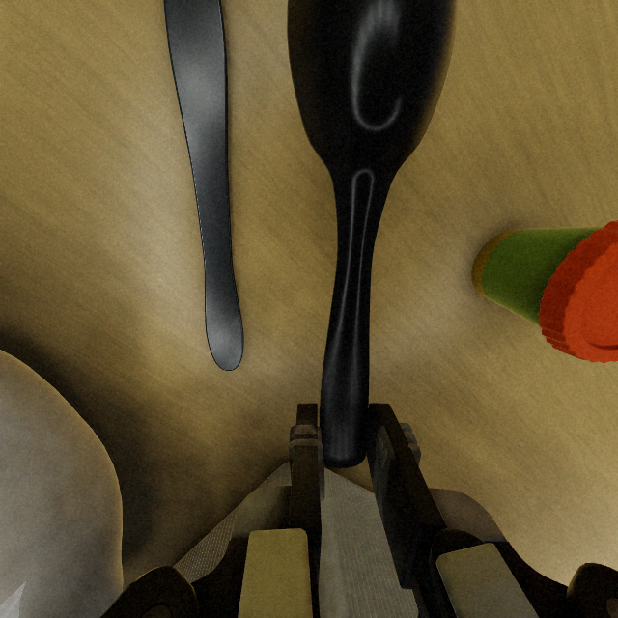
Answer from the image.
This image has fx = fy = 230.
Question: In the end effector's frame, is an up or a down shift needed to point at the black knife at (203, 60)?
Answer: up

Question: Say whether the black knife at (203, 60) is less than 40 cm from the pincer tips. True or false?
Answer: true

